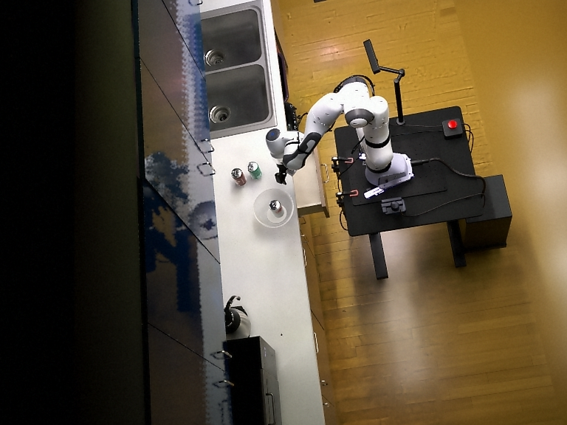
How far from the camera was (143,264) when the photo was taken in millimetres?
2024

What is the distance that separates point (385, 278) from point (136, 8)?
233.1 cm

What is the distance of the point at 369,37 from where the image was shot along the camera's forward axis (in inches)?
191.07

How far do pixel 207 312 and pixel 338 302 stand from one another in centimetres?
175.1

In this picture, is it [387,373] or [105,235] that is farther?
[387,373]

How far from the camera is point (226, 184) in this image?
12.016 feet

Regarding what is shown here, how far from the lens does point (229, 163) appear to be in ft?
12.158

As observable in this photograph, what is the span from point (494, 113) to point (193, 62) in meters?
2.209

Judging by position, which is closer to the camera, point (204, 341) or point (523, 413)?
point (204, 341)

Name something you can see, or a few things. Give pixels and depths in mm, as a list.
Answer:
- frosted bowl [284,197]: 3530 mm
- cupboard door [172,297]: 2203 mm

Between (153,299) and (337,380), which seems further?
(337,380)

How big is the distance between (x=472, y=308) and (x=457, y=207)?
889mm

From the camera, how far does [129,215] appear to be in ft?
6.612

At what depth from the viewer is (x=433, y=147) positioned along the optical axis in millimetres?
3528

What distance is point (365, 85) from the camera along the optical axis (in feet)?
9.565

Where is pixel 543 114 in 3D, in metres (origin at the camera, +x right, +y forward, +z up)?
(1.585, 4.398, 0.597)

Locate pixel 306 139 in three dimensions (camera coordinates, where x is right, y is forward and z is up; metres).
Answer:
(0.097, 3.009, 0.304)

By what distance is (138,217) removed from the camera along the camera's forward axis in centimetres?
208.4
